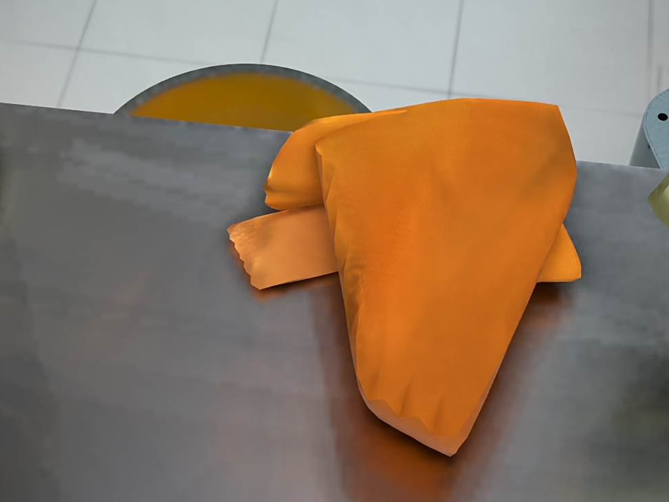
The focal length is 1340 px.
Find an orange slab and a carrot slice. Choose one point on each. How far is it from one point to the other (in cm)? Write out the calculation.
Orange slab: at (481, 210), depth ≈ 36.8 cm
Carrot slice: at (269, 247), depth ≈ 39.5 cm
Difference across the image ≈ 5.8 cm
Depth difference = 39.5 − 36.8 = 2.7 cm
Straight-line distance = √(difference across the image² + depth difference²) = √(5.8² + 2.7²) = 6.4 cm
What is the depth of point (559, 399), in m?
0.367
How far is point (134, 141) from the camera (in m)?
0.429
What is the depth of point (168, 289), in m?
0.396
